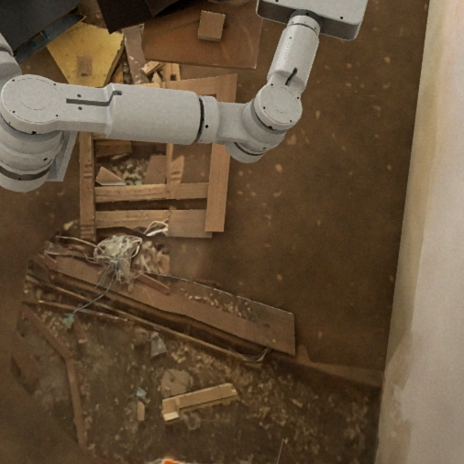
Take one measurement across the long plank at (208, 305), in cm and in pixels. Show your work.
Real span ~ 52.7 cm
Edge pixels: (127, 277), (294, 335)
Span in the image = sqrt((294 - 127)**2 + (335 - 277)**2) = 177 px
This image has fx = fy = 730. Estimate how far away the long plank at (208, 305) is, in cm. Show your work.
Distance from the camera = focal length * real span / span in the image = 730 * 52.7 / 177 = 217.4 cm
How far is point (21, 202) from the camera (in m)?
2.291
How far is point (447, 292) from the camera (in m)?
1.722
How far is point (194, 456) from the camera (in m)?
2.198
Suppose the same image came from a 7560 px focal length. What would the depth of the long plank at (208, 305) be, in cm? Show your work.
Distance from the camera = focal length * real span / span in the image = 7560 * 52.7 / 177 = 2250.9 cm
